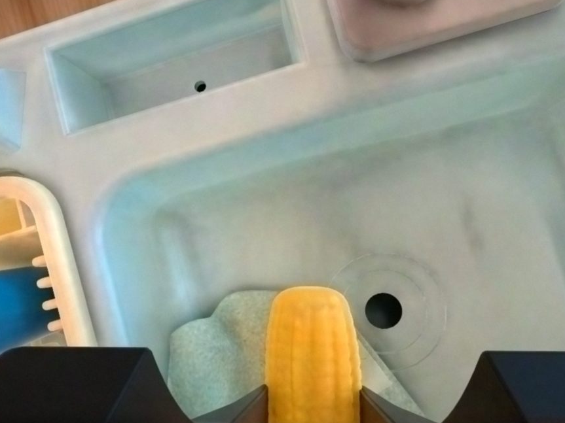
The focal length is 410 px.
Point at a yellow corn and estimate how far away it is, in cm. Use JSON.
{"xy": [317, 339], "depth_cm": 13.7}
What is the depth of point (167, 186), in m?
0.179
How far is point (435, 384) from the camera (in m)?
0.202
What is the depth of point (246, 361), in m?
0.203
